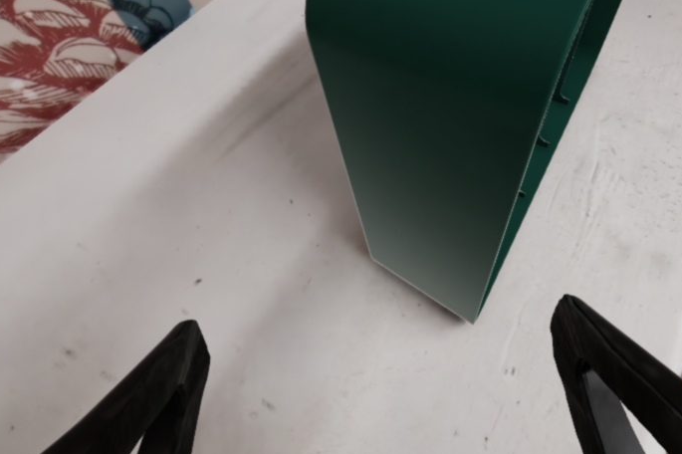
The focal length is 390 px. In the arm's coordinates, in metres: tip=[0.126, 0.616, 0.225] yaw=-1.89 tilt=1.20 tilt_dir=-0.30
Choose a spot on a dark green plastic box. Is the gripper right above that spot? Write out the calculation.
Dark green plastic box: at (404, 24)
Going straight down, the gripper lands at: (389, 392)
Offset right in the picture ≈ 0.013 m
Offset up in the picture ≈ 0.076 m
Picture right, in the arm's axes = (cos(yaw), sin(yaw)) = (cos(-1.89), sin(-1.89)) = (-0.314, -0.949)
Picture up, in the arm's axes = (-sin(yaw), cos(yaw)) = (0.949, -0.314)
Move = offset right × picture right + offset up × picture up = 0.013 × (-0.314, -0.949) + 0.076 × (0.949, -0.314) = (0.068, -0.036) m
Target = tip + move = (0.126, 0.616) + (0.068, -0.036) = (0.194, 0.580) m
Length of the move = √(0.068² + (-0.036)²) = 0.077 m
Lined up (within 0.02 m)? 0.077 ≥ 0.02, so no
